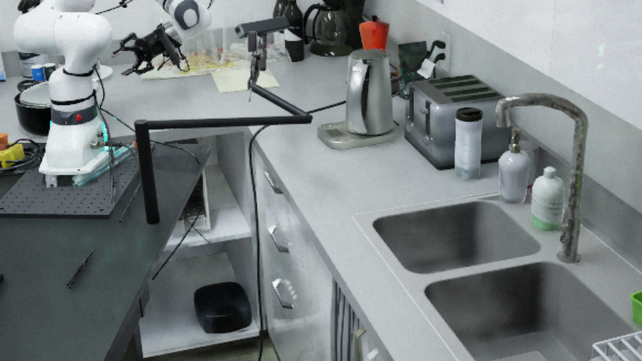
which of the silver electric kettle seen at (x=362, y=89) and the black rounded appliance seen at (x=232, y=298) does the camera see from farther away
Farther: the black rounded appliance
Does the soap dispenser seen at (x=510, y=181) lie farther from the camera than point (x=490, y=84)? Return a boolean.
False
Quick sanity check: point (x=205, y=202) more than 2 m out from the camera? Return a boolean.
True
